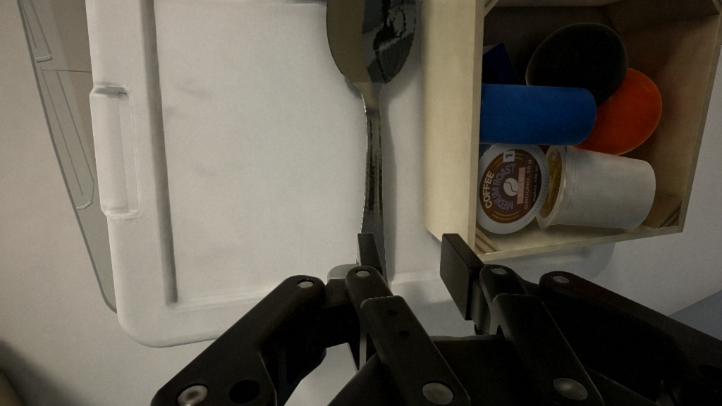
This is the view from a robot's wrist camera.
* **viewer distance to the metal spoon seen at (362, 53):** 20.2 centimeters.
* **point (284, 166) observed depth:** 20.5 centimeters.
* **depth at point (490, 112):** 17.0 centimeters.
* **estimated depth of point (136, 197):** 18.4 centimeters.
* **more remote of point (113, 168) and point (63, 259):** Point (63, 259).
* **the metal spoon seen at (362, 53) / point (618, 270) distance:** 45.8 centimeters.
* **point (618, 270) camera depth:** 47.8 centimeters.
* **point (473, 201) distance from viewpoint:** 17.8 centimeters.
